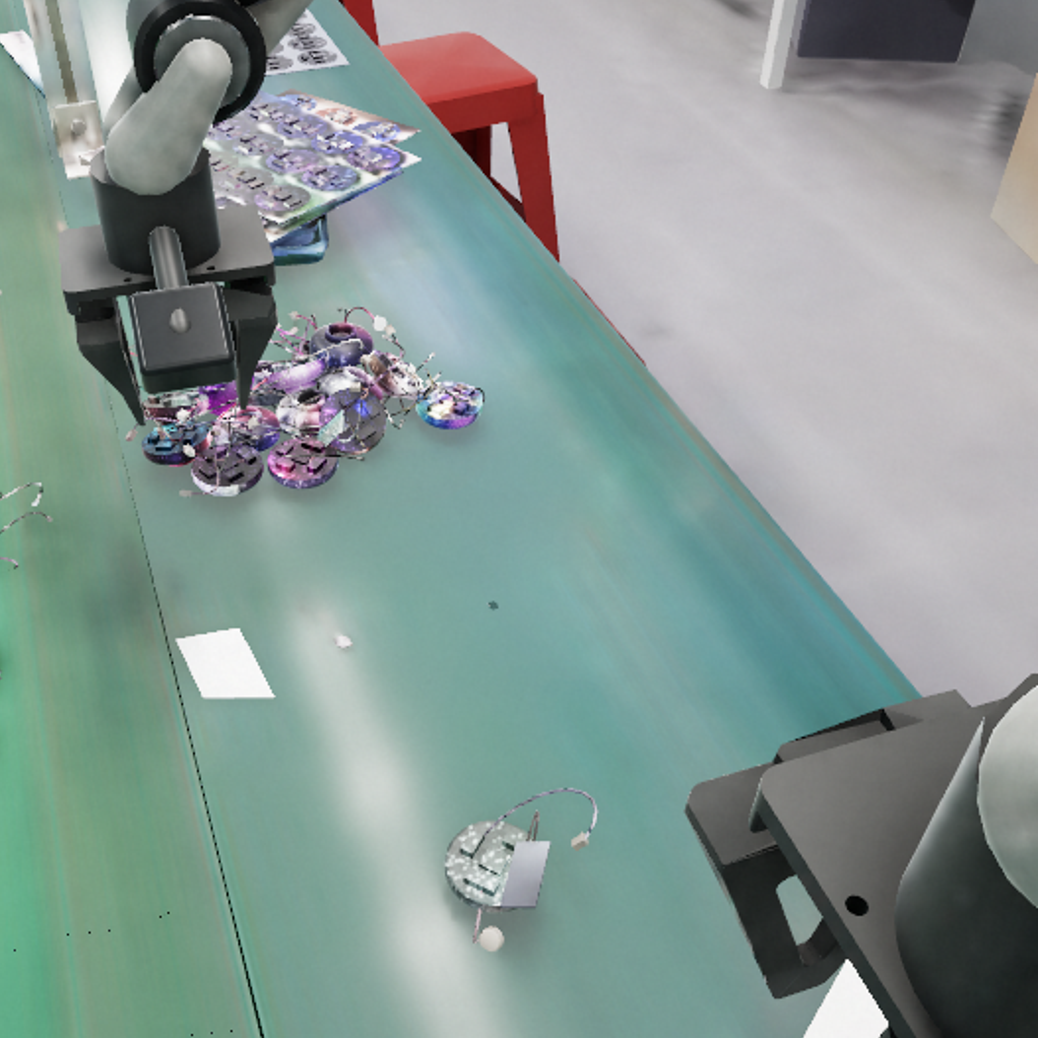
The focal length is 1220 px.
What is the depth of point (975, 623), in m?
1.672
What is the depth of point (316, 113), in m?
1.036
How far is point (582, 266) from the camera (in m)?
2.412
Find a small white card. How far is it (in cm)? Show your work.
Position in the image: (223, 660)
Endpoints: (196, 681), (251, 655)
Span in pixels = sqrt((251 - 196)**2 + (681 - 655)**2) = 61 px
Actual span ~ 3.1 cm
Depth = focal length * actual span / span in pixels = 1220 * 3.1 / 61 = 62.0 cm
